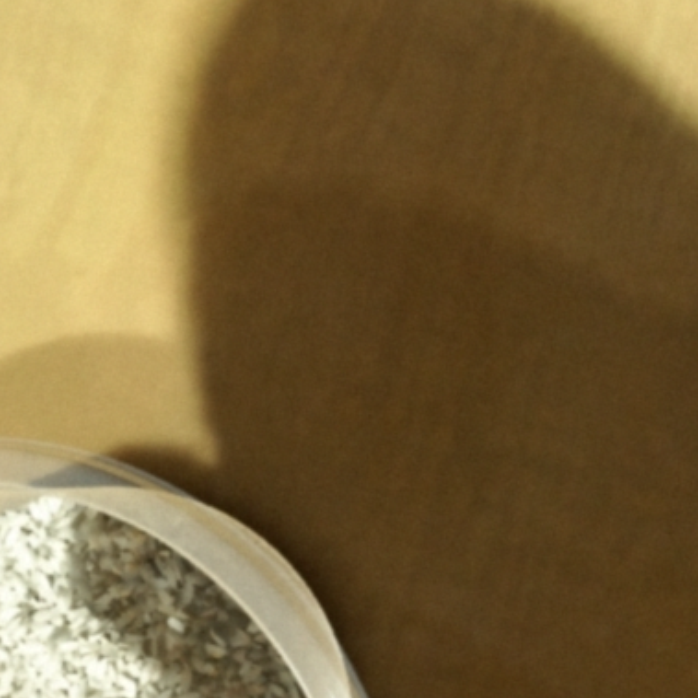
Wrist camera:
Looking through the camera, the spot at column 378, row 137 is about 18.9 cm away.
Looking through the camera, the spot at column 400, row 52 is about 19.1 cm away.
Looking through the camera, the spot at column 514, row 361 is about 17.9 cm away.
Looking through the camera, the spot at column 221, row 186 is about 19.0 cm away.
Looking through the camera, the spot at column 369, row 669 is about 17.1 cm away.
